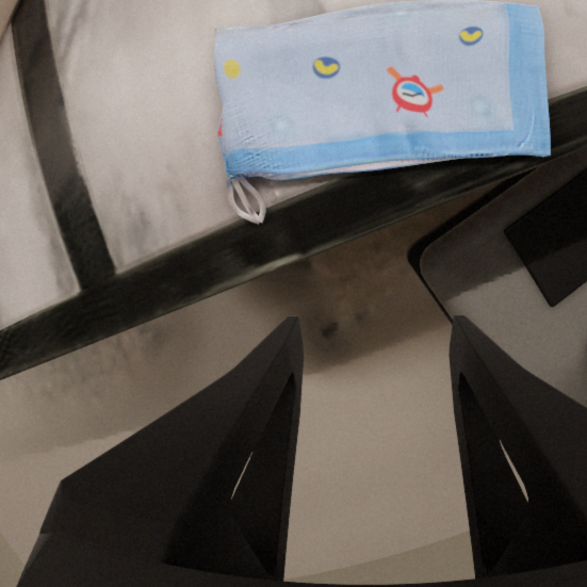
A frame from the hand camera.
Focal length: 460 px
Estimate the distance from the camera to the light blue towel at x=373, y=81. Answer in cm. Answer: 30.8
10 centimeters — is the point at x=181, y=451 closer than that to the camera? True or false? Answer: True.
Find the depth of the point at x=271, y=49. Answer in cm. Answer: 30.4
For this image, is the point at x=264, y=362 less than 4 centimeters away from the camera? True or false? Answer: False.
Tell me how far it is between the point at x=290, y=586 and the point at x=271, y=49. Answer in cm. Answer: 33.5
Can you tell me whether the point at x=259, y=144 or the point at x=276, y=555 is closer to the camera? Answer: point at x=276, y=555
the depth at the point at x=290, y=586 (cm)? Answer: 4.1
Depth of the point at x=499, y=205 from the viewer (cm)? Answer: 62.6
